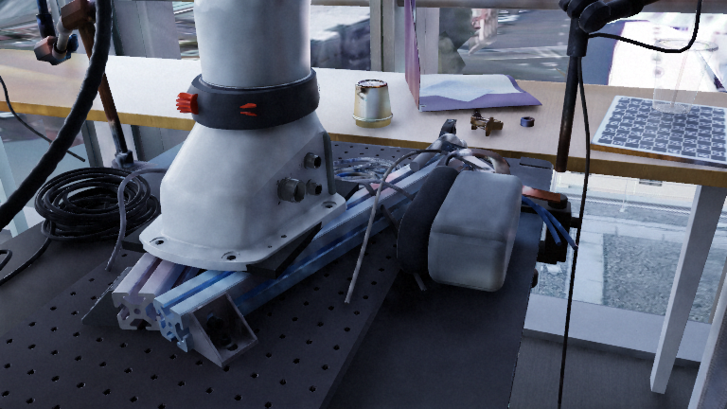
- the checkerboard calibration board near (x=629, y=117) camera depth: 104.8 cm.
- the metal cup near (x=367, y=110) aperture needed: 6.4 cm.
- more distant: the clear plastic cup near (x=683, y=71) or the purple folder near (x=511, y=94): The purple folder.
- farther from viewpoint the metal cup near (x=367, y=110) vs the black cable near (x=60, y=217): The metal cup.
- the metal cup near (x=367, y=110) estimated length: 9.2 cm.
